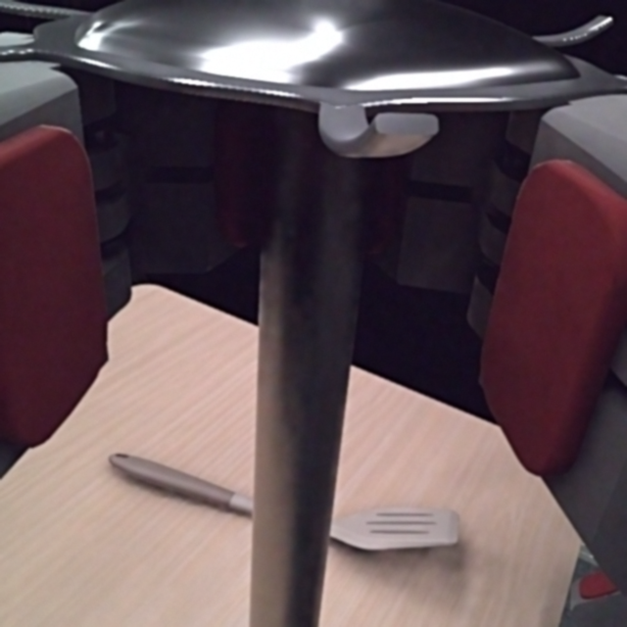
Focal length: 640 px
Depth comparison between the utensil stand at pixel x=365, y=53 and the slotted spatula at pixel x=409, y=526: which is farther?
slotted spatula
Estimate depth: the spot at pixel x=16, y=419. Measure in cm. Digits only.
6.1
How far does the spot at pixel x=85, y=404 lie from the point of view of this shot, in cm? Digits only.
64.1
what depth is the spot at pixel x=189, y=458 at
Measure in cm. Digits only.
59.0
